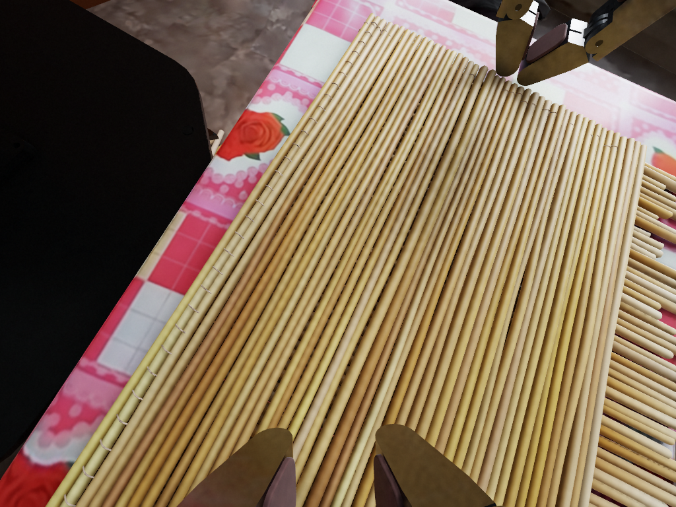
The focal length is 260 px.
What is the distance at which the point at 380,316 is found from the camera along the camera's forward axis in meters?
0.194

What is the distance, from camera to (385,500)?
106mm

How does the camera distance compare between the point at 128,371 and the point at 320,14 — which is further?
the point at 320,14

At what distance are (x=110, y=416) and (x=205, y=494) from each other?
0.375 ft

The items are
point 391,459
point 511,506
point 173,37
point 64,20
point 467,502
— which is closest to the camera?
point 467,502

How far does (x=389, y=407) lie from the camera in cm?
18.3

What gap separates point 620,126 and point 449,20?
0.749 feet

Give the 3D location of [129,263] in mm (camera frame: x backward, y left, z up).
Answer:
(-251, 202, -9)

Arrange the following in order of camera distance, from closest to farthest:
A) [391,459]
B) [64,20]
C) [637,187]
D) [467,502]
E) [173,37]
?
1. [467,502]
2. [391,459]
3. [637,187]
4. [64,20]
5. [173,37]

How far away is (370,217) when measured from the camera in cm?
21.4

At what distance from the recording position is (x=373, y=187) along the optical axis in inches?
8.65

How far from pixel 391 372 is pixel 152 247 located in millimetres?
252

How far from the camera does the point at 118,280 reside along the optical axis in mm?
246

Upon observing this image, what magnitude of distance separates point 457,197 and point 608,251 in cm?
14.5

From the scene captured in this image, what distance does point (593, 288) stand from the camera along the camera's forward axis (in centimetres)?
22.1

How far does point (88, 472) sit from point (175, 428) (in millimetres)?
51

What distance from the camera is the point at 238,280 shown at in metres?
0.193

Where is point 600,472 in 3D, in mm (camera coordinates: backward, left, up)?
(-192, -195, -163)

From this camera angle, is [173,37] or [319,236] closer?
[319,236]

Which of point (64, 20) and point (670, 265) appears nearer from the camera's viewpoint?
point (670, 265)

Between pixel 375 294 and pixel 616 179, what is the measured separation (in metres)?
0.269

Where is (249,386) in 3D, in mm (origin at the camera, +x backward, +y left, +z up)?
(-174, 59, -89)

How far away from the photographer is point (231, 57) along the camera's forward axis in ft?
2.056
